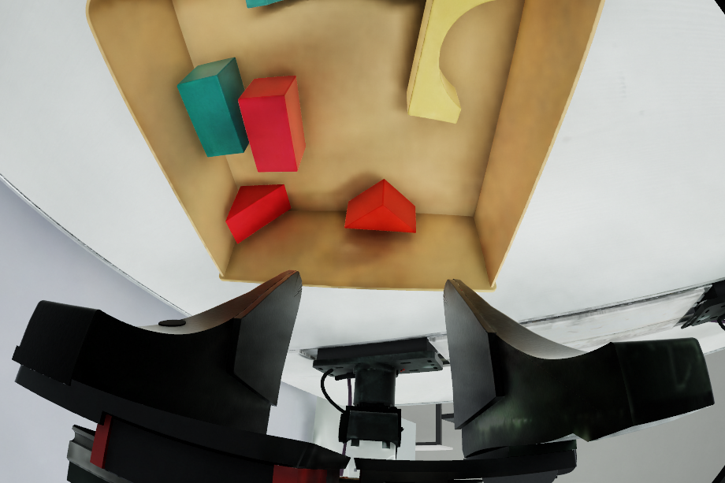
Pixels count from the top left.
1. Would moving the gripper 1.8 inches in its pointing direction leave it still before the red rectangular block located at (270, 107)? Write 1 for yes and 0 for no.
1
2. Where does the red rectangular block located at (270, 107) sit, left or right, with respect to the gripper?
left
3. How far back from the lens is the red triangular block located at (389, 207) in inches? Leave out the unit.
8.2
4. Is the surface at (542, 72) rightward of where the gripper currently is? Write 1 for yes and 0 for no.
1
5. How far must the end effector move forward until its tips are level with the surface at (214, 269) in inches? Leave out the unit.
3.6
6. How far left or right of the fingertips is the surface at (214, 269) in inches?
7.1 to the left
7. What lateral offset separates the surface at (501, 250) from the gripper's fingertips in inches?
2.8 to the right
